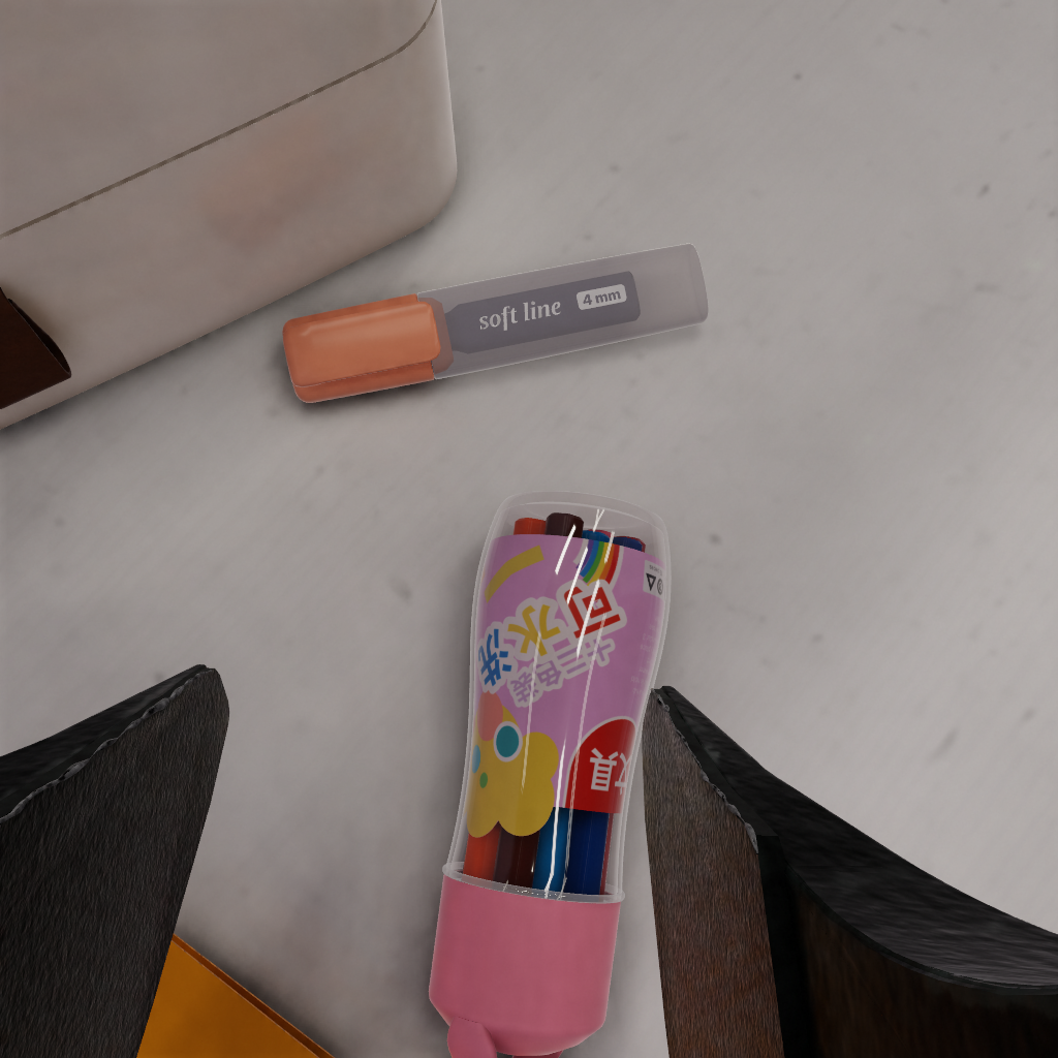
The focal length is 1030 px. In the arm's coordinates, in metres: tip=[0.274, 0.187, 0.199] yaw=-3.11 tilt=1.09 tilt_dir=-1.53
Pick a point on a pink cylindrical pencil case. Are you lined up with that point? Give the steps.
Pink cylindrical pencil case: pixel (555, 837)
Where the gripper would land if lowered straight down: (469, 712)
Error right in the image ~ 0.022 m
Error up in the image ~ -0.029 m
Image right, in the arm's axes = (cos(yaw), sin(yaw)) = (cos(-3.11), sin(-3.11)) = (-1.000, -0.032)
Image up, in the arm's axes = (-sin(yaw), cos(yaw)) = (0.032, -1.000)
Move = error right * image right + error up * image up = 0.022 * (-1.000, -0.032) + (-0.029) * (0.032, -1.000) = (-0.023, 0.028) m
Target = tip + move = (0.274, 0.187) + (-0.023, 0.028) = (0.251, 0.215) m
Distance to move = sqrt((-0.023)**2 + 0.028**2) = 0.036 m
Lined up (within 0.02 m)? 0.036 >= 0.02, so no
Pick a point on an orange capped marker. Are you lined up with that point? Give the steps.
Orange capped marker: pixel (632, 280)
Where the gripper would land if lowered straight down: (469, 712)
Error right in the image ~ 0.040 m
Error up in the image ~ 0.123 m
Image right, in the arm's axes = (cos(yaw), sin(yaw)) = (cos(-3.11), sin(-3.11)) = (-1.000, -0.032)
Image up, in the arm's axes = (-sin(yaw), cos(yaw)) = (0.032, -1.000)
Move = error right * image right + error up * image up = 0.040 * (-1.000, -0.032) + 0.123 * (0.032, -1.000) = (-0.036, -0.124) m
Target = tip + move = (0.274, 0.187) + (-0.036, -0.124) = (0.238, 0.063) m
Distance to move = sqrt((-0.036)**2 + (-0.124)**2) = 0.129 m
Lined up (within 0.02 m)? 0.129 >= 0.02, so no
